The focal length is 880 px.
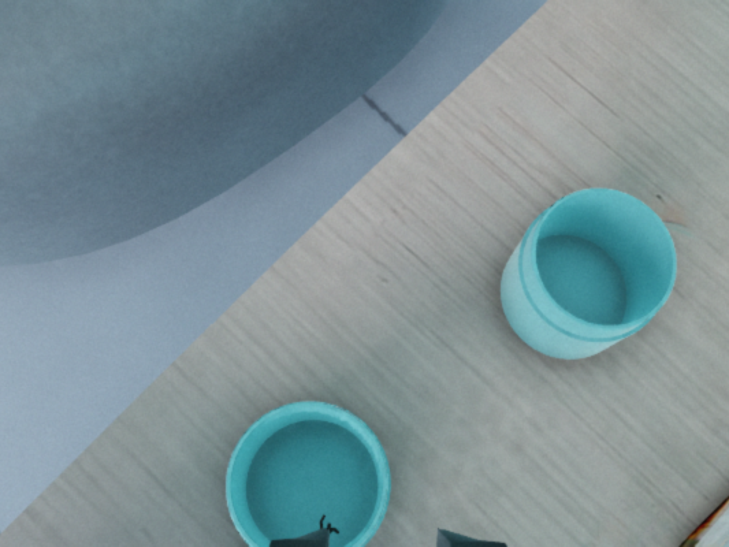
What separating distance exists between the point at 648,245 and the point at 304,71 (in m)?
0.252

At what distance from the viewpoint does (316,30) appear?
466 mm

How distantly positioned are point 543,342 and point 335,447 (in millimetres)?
84

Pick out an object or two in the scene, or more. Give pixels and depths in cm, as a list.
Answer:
- blue holder (592, 276): 33.7 cm

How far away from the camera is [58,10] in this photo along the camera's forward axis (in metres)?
0.395

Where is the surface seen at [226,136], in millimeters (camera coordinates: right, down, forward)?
(-77, -77, 497)

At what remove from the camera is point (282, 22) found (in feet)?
1.452

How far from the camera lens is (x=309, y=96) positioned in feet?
1.731

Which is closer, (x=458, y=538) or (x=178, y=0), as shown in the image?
(x=458, y=538)

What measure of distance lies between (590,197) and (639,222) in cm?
2.0

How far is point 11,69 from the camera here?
1.295ft

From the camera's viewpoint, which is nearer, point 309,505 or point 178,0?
point 309,505

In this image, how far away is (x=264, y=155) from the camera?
0.565 m

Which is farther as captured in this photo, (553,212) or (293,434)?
(293,434)

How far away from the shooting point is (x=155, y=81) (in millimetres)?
421

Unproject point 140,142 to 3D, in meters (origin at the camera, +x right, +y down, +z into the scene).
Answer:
(-0.114, -0.066, 0.450)

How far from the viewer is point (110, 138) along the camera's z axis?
0.435 metres

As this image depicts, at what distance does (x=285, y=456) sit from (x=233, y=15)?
21.8 centimetres
